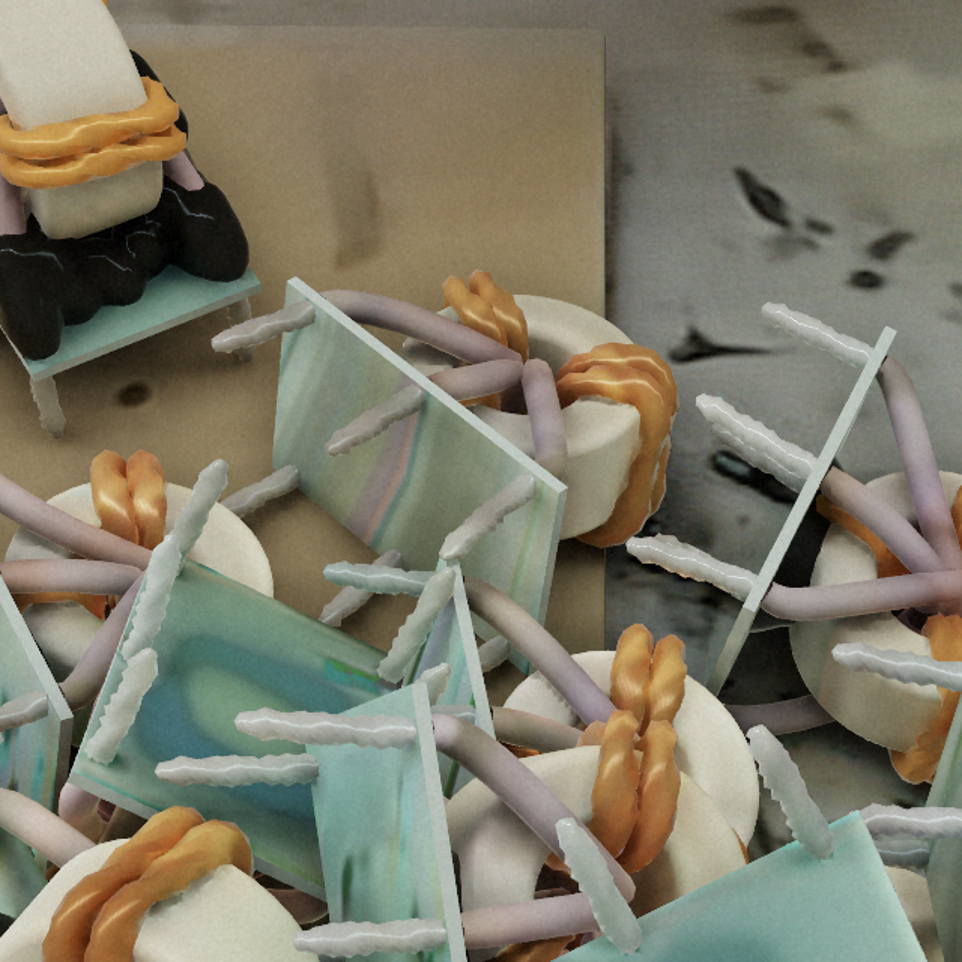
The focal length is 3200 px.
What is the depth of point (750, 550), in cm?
32.2
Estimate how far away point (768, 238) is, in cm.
35.0
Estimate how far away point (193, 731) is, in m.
0.266
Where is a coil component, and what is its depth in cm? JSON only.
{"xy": [42, 179], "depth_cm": 30.5}
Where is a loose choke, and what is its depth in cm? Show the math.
Location: (475, 394)
Edge pixels: (212, 339), (661, 503)
Size in the image = sqrt((661 - 212)^2 + (503 - 339)^2) = 478 px
True size ≈ 4.7 cm
Depth = focal length * true size / size in the image = 3200 * 4.7 / 478 = 31.5 cm
